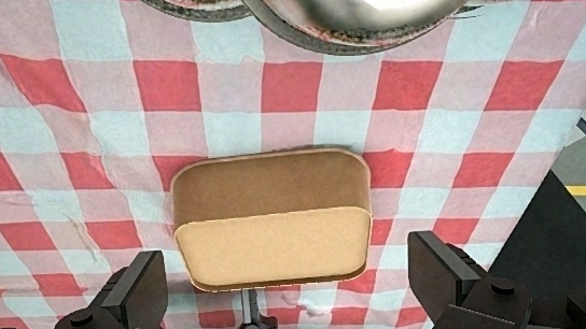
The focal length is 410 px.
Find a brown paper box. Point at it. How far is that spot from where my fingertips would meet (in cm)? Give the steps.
Where the fingertips would meet: at (286, 259), depth ≈ 15.0 cm
Brown paper box: at (301, 241), depth ≈ 31.7 cm
Ahead = object depth − fingertip depth = 31.7 − 15.0 = 16.7 cm
Right of the fingertips ≈ 1.6 cm
Down from the fingertips ≈ 3.0 cm
Straight-line distance = √(ahead² + right² + down²) = √(16.7² + 1.6² + 3.0²) = 17.0 cm
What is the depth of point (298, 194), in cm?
29.4
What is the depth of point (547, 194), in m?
0.658
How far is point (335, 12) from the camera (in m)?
0.158
